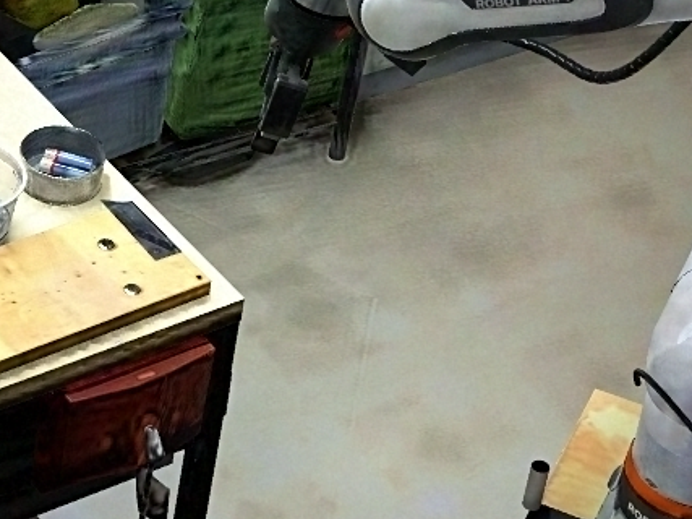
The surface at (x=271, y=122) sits 2.9 meters from the camera.
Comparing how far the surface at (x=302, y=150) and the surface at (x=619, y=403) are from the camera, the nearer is the surface at (x=619, y=403).
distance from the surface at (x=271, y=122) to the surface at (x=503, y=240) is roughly 1.9 meters
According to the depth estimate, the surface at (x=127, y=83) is 4.6 meters from the camera.
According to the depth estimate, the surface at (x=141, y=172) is 4.7 meters from the camera.
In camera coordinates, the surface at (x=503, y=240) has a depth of 4.8 meters.
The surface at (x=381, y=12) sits 2.7 meters from the camera.
